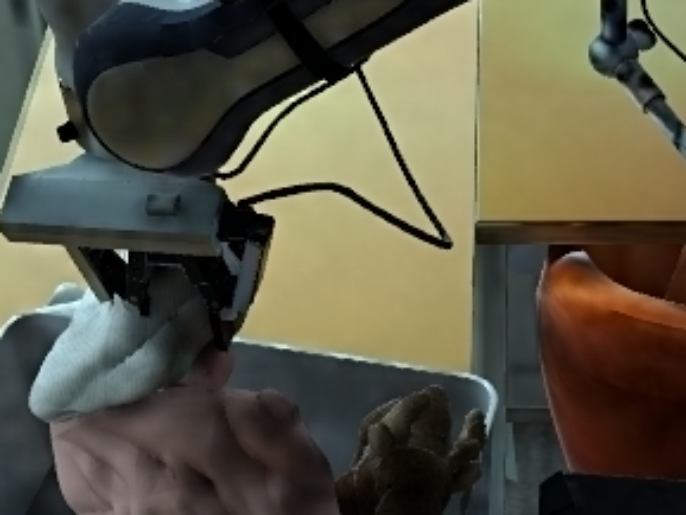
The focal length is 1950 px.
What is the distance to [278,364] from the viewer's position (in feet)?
4.717

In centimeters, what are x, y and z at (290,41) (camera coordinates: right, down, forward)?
(-2.5, -10.4, 94.5)

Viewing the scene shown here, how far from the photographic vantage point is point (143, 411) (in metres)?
1.263

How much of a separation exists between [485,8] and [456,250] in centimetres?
40.0

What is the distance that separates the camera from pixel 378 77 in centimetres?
197.3

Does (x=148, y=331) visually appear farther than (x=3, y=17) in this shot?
No

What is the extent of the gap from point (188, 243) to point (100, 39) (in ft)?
0.500

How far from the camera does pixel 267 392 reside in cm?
123.3

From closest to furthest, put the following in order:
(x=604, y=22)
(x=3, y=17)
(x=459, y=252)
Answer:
(x=604, y=22) → (x=459, y=252) → (x=3, y=17)

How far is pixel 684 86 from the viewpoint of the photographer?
1932 millimetres

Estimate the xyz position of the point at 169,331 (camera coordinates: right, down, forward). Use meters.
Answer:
(-0.112, 0.048, 1.260)

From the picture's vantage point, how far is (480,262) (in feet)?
6.658

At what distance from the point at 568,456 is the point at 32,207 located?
3.140 feet

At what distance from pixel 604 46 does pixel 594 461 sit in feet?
1.716

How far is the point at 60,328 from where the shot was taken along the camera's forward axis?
1477 millimetres

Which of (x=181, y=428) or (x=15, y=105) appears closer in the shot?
(x=181, y=428)

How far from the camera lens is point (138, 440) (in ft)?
4.156
